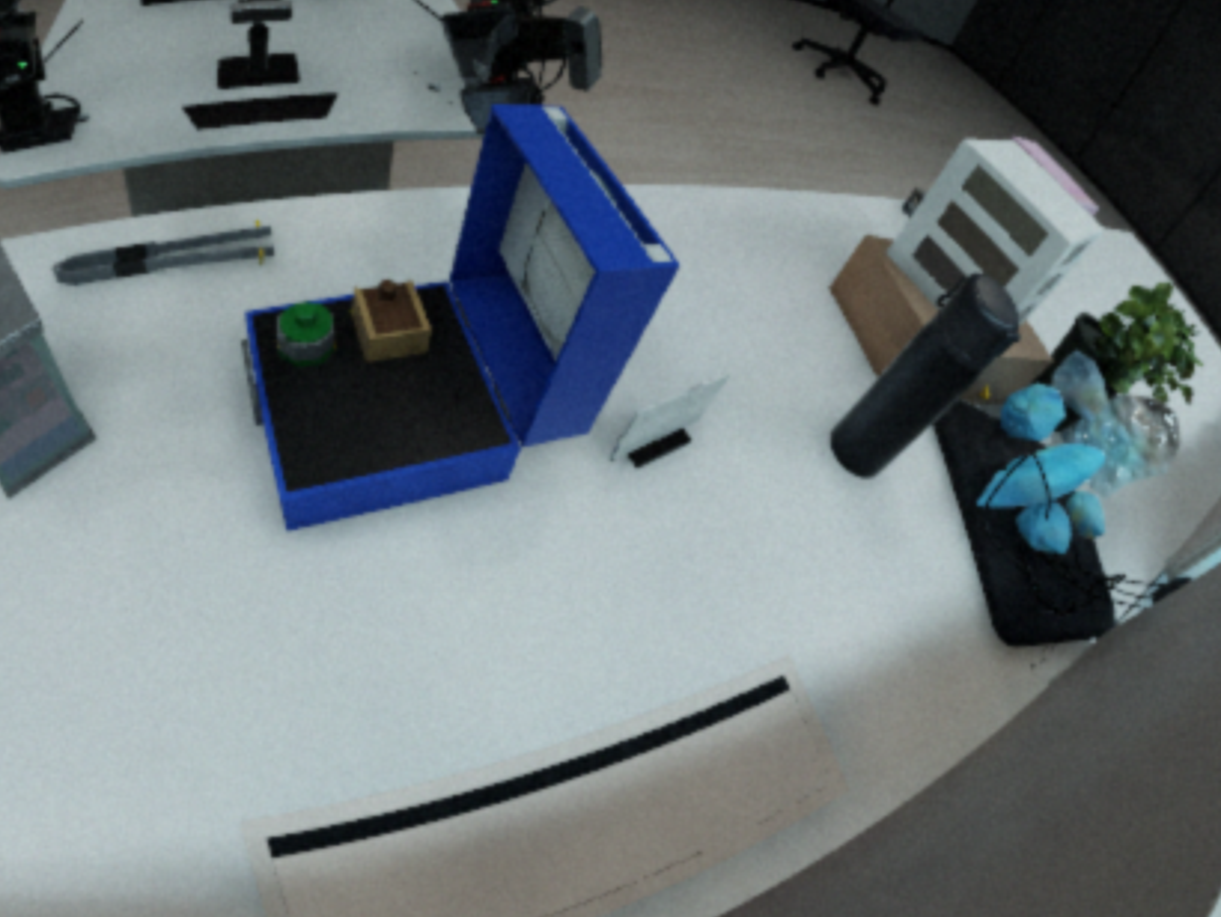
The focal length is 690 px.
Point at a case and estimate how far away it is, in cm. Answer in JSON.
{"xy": [349, 451], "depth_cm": 44.6}
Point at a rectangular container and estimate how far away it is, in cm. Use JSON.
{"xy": [4, 400], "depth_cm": 35.4}
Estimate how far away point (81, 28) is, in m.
0.79
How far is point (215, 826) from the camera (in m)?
0.33
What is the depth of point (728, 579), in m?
0.51
